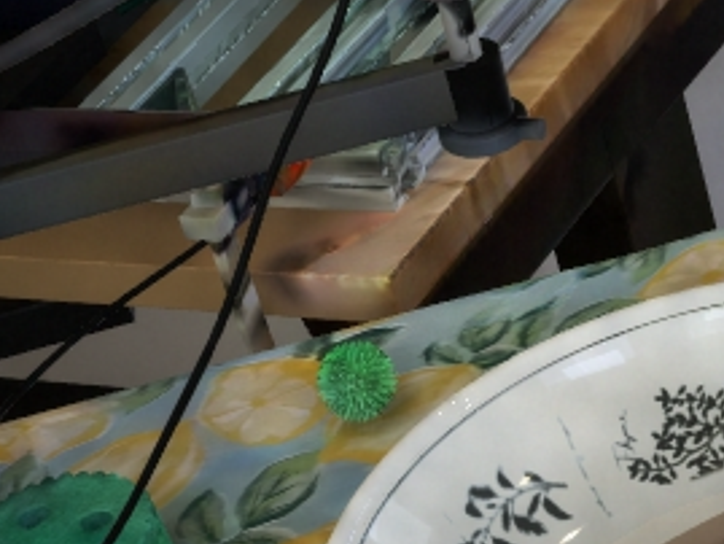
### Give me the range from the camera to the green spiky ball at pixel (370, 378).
137 cm

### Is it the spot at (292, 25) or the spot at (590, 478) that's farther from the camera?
the spot at (292, 25)

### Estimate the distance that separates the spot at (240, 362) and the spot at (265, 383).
3 cm

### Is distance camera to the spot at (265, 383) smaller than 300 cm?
yes

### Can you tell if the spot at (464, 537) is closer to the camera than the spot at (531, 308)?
yes

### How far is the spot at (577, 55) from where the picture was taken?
164 cm

